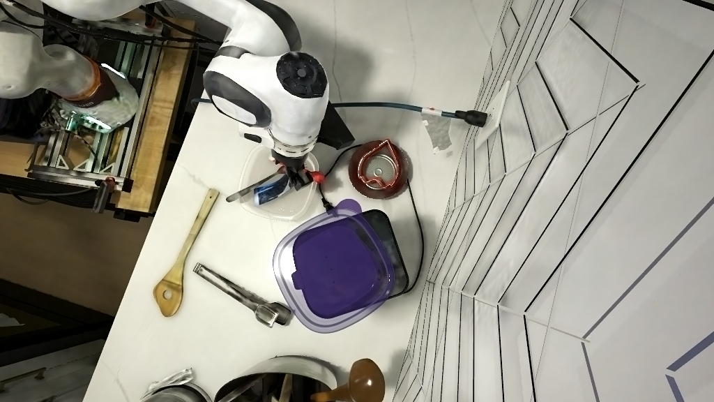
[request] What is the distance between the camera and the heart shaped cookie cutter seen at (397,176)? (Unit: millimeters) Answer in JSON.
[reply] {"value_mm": 821}
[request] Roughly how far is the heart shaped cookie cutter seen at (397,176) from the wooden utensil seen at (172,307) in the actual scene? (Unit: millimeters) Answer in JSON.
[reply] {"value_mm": 572}
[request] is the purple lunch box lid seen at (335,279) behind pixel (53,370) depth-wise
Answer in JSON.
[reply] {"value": false}
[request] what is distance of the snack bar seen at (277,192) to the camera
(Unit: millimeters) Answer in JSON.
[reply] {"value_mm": 860}
